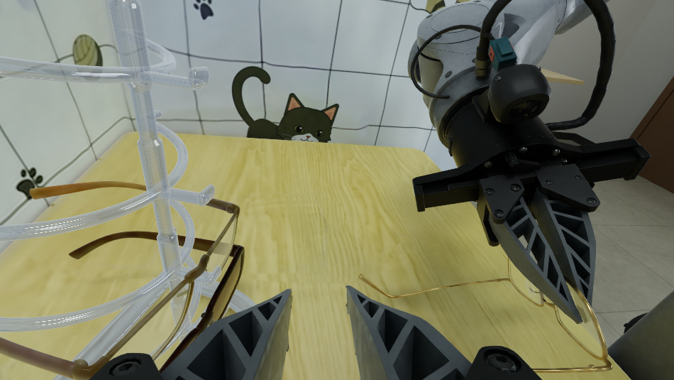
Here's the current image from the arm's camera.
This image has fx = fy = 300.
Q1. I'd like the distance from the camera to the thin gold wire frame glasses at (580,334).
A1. I'd say 166 mm.

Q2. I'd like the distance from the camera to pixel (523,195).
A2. I'd say 221 mm.

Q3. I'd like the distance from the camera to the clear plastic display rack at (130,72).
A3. I'd say 117 mm.

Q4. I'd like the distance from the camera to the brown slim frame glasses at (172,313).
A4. I'd say 164 mm.

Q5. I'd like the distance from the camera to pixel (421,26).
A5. I'd say 302 mm.

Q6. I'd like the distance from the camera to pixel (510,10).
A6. I'd say 317 mm.

